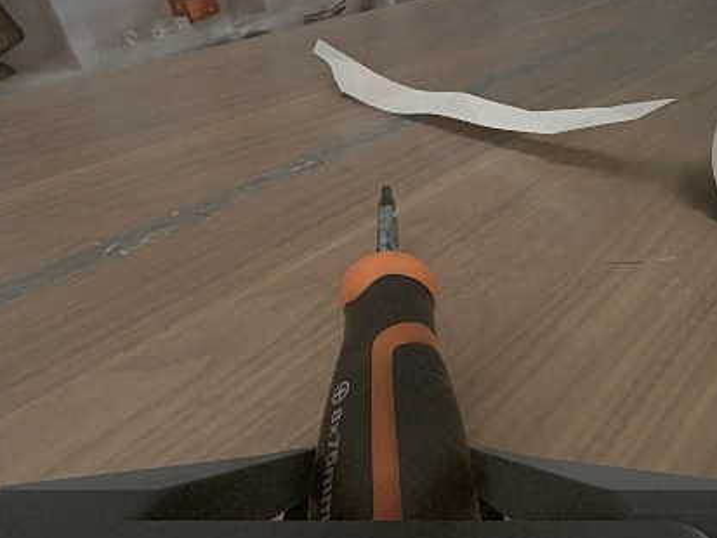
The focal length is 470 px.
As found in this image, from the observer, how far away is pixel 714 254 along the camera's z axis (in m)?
0.227

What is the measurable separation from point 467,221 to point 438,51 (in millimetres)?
297

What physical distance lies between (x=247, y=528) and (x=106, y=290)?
22.2 centimetres

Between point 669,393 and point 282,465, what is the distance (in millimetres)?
159

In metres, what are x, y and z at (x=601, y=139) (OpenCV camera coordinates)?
(0.176, -0.091, 0.329)

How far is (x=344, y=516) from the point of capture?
0.083m

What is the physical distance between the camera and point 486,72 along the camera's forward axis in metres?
0.439

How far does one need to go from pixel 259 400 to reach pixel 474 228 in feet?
0.481

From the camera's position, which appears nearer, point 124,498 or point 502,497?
point 124,498

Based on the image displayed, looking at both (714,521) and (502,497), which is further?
(502,497)

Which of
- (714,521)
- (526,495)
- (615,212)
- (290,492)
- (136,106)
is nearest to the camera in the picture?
(714,521)

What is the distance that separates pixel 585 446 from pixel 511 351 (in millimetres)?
48

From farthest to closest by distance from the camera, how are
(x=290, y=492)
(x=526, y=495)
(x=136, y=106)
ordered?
(x=136, y=106), (x=290, y=492), (x=526, y=495)

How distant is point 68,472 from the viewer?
161 millimetres

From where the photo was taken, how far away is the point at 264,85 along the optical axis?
16.88 inches

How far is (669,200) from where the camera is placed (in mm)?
266

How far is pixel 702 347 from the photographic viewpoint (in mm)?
181

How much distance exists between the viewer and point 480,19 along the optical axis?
1.873ft

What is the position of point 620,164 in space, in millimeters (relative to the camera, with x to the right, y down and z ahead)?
(175, -68, 301)

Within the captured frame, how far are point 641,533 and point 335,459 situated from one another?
68 millimetres

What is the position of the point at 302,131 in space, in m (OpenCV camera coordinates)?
(-0.036, -0.098, 0.358)

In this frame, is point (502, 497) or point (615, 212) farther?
point (615, 212)

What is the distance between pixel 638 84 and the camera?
0.405 metres
